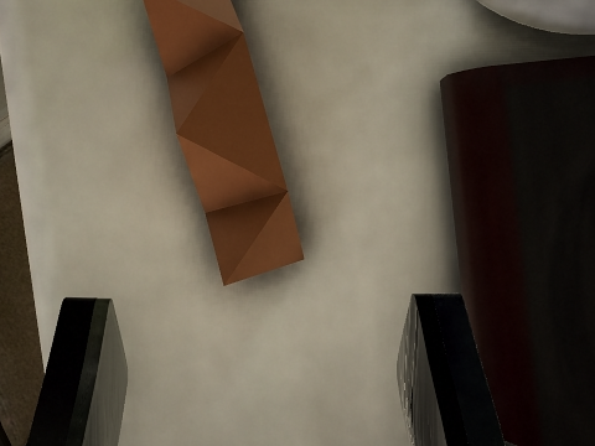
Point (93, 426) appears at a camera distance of 9.7 centimetres.
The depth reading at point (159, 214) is 17.8 centimetres.
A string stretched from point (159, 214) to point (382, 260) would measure 5.5 centimetres.
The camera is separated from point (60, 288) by 17.7 centimetres.
